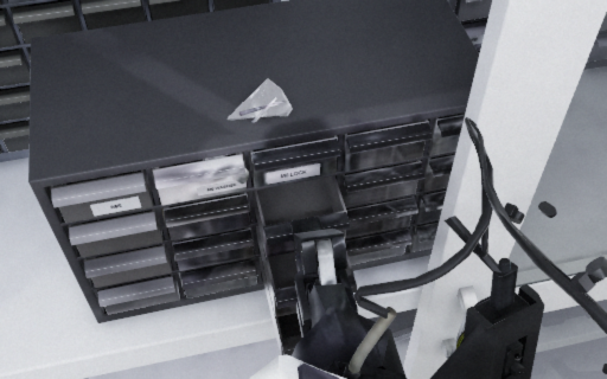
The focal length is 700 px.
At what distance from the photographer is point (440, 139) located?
546mm

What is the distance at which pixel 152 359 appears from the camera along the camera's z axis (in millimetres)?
648

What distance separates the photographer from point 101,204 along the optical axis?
512 millimetres

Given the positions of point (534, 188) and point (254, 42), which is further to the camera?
point (254, 42)

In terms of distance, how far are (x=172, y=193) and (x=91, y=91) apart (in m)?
0.102

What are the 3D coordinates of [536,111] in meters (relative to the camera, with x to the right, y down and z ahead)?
(0.150, -0.050, 0.454)

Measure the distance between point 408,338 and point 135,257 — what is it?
1.493ft

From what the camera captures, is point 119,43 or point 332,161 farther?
point 119,43

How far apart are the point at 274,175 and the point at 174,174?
77 millimetres

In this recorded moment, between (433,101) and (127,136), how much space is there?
22.7 centimetres

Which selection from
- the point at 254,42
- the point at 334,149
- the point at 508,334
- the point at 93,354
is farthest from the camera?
the point at 93,354

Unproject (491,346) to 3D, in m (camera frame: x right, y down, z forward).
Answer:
(0.093, 0.078, 0.349)

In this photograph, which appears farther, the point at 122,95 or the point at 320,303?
the point at 122,95

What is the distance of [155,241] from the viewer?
1.841 ft

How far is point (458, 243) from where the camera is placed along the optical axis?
559 mm

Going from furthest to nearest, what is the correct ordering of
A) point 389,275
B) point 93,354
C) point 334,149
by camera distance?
point 389,275 > point 93,354 > point 334,149

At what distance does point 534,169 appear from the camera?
0.504 metres

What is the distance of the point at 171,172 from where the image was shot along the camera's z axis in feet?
1.639

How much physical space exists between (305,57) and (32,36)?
268 mm

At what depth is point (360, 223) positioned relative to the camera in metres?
0.590

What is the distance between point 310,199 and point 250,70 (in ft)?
0.389

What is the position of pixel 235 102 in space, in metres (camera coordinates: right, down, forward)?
(-0.051, -0.065, 0.528)

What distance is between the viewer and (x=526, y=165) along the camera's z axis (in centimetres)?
49.7
